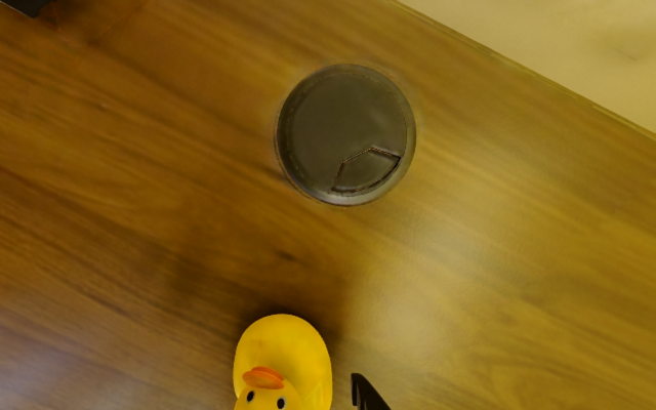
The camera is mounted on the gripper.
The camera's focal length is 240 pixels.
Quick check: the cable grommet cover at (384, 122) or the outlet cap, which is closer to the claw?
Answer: outlet cap
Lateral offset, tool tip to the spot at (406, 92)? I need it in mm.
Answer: right: 42
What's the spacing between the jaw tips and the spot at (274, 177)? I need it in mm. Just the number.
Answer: 102
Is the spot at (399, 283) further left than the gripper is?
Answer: no
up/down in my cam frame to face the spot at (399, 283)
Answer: up
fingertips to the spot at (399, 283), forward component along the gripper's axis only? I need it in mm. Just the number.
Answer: 16
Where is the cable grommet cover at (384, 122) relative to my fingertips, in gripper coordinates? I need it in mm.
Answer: right: 31, up: 124, forward: 10
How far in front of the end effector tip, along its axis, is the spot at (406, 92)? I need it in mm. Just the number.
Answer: 12
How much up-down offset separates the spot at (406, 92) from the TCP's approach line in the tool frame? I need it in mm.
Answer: up: 139
